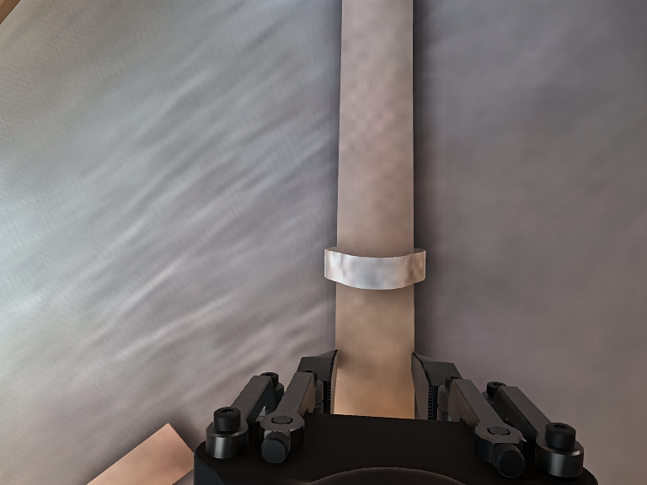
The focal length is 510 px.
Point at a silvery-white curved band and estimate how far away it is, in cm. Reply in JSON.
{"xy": [363, 266], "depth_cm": 20.1}
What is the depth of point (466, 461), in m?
0.12
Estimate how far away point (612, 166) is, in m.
0.23
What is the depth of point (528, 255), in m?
0.24
